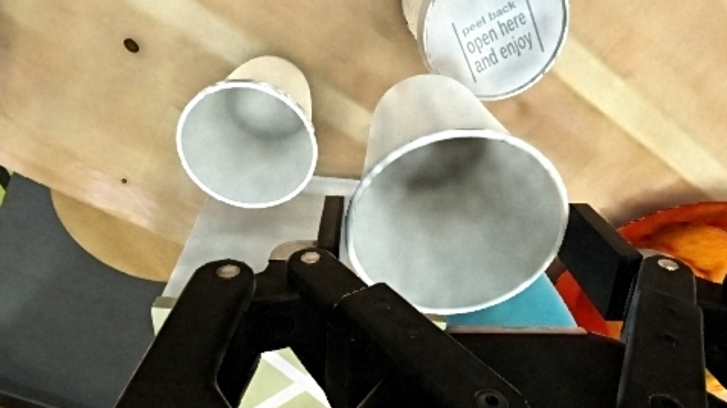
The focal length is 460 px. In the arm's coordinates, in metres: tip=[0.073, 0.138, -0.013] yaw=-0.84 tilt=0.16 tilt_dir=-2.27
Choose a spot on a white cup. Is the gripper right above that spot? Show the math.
White cup: pixel (428, 188)
Going straight down, the gripper lands at: (425, 133)
Offset right in the picture ~ 0.003 m
Offset up in the picture ~ -0.028 m
Picture right, in the arm's axes = (cos(yaw), sin(yaw)) = (cos(-0.84), sin(-0.84)) = (0.667, -0.745)
Picture up, in the arm's axes = (-sin(yaw), cos(yaw)) = (0.745, 0.667)
Move = offset right * picture right + offset up * picture up = 0.003 * (0.667, -0.745) + (-0.028) * (0.745, 0.667) = (-0.019, -0.021) m
New position = tip + move = (0.073, 0.138) + (-0.019, -0.021) = (0.054, 0.117) m
Distance to move = sqrt((-0.019)**2 + (-0.021)**2) = 0.028 m
Lined up (within 0.02 m)? 0.028 >= 0.02, so no
